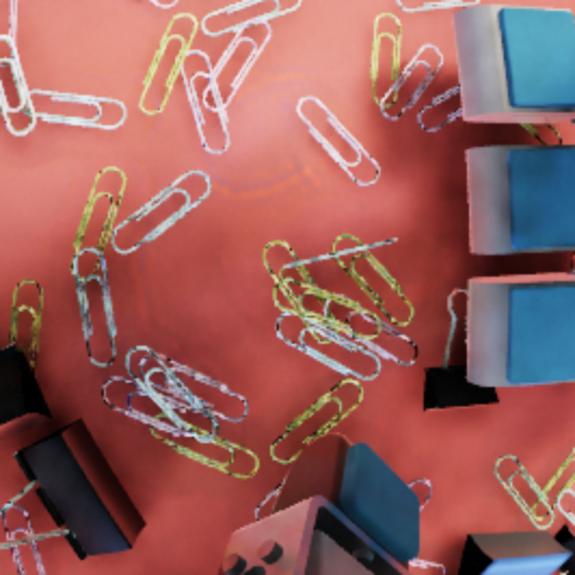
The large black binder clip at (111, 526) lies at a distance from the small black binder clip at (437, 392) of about 81 millimetres.
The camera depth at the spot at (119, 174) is 127 millimetres.
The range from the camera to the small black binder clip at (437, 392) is 132 millimetres.
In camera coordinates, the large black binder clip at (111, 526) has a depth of 115 millimetres.
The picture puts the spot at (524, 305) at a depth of 119 millimetres.
